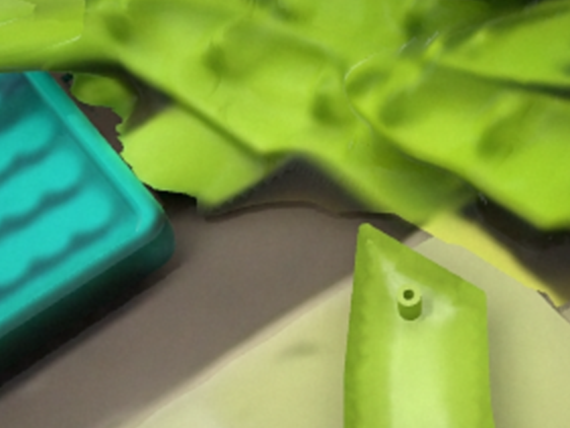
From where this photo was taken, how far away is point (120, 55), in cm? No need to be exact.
21 centimeters.
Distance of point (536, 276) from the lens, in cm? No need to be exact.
18 centimeters.
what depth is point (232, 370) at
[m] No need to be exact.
0.18 meters.
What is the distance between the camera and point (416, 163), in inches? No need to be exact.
8 inches.
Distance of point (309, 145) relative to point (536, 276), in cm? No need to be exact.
7 centimeters.
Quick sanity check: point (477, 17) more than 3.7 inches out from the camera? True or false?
True.
